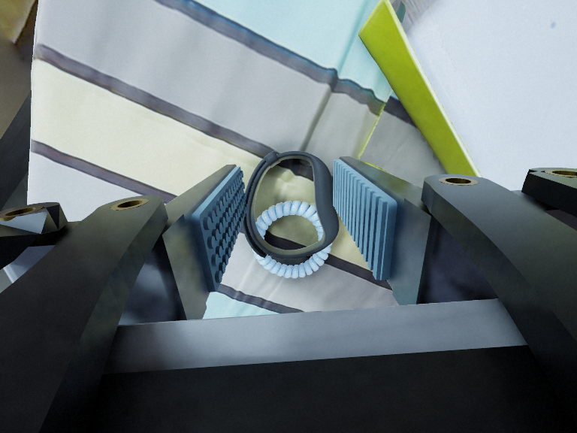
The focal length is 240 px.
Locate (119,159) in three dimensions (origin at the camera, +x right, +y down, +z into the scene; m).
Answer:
(-0.106, -0.035, 0.152)

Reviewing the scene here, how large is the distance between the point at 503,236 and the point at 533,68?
0.590 feet

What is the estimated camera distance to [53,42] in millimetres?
130

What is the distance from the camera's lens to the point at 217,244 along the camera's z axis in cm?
6.7

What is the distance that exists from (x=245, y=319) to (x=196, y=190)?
56 millimetres

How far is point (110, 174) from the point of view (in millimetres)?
154

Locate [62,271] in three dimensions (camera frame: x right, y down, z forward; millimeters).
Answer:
(-23, 6, 25)

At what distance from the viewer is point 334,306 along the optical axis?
193mm

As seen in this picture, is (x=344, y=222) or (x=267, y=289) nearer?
(x=344, y=222)

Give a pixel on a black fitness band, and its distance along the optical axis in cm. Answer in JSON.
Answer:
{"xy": [330, 231], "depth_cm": 13.8}

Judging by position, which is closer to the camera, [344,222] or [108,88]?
[344,222]

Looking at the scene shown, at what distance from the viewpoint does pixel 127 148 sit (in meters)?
0.15

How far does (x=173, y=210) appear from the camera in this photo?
2.22 inches

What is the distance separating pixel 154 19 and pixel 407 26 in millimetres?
134

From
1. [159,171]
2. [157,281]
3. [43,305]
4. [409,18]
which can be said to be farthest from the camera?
[159,171]

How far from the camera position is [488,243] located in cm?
2.5

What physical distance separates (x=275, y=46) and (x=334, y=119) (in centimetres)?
5.1

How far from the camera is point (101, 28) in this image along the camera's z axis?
0.419 feet
